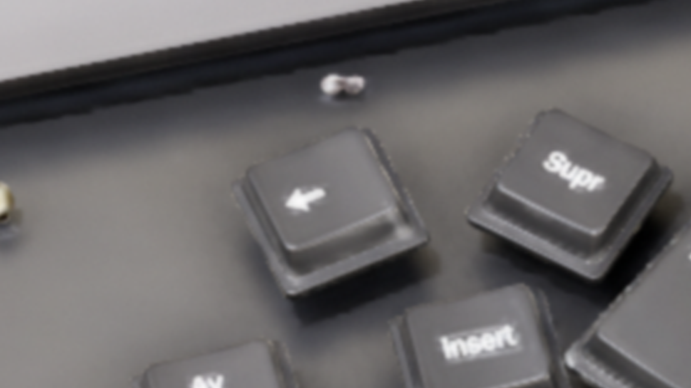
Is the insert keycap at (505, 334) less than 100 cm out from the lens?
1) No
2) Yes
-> 2
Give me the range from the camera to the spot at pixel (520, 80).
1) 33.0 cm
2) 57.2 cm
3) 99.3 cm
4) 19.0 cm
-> 2
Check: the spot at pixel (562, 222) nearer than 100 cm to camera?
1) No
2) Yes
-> 2
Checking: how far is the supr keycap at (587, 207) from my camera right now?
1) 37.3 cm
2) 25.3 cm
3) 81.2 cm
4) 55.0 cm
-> 4
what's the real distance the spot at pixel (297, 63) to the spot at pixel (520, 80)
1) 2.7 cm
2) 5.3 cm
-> 1
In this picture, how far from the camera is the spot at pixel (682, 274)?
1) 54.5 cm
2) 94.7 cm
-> 1
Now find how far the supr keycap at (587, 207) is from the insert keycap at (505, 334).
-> 1.9 cm
